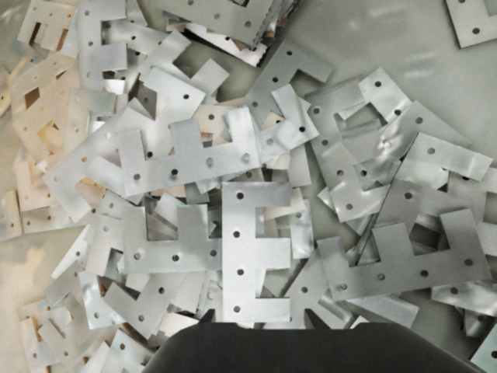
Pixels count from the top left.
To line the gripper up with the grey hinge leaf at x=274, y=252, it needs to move eleven millimetres right.
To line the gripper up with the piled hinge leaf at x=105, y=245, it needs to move one hundred twenty-six millimetres left.
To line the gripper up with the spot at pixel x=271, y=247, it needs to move nine millimetres right.
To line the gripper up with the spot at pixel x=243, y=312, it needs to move eleven millimetres left.
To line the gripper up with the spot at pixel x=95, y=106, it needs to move one hundred forty-five millimetres left.
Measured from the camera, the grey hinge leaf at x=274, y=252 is one hundred twenty-eight millimetres away.
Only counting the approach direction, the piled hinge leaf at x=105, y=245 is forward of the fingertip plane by thirty-one millimetres.
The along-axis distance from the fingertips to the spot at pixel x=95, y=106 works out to fifty-eight millimetres.
